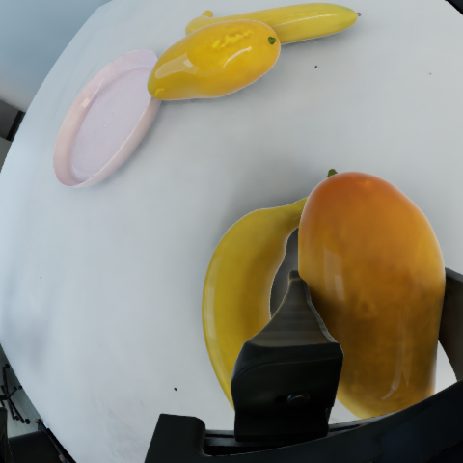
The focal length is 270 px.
TCP move to the pink plate at pixel [119, 125] (L/R, U/D, F/B):
20 centimetres to the left, 9 centimetres up and 17 centimetres forward
